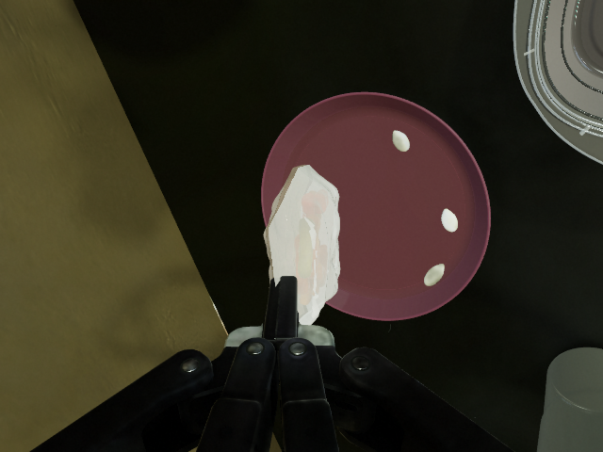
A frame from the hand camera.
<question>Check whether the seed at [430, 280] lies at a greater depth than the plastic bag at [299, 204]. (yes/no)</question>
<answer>Yes</answer>
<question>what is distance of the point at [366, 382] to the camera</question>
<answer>105 mm</answer>
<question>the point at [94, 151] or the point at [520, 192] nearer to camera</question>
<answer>The point at [520, 192]</answer>
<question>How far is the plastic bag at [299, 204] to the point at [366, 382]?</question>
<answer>84 mm</answer>
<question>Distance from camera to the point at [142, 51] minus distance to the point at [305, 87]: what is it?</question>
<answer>68 mm</answer>
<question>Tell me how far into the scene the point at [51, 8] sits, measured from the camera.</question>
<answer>381 mm</answer>
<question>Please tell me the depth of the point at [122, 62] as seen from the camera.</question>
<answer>399 mm</answer>
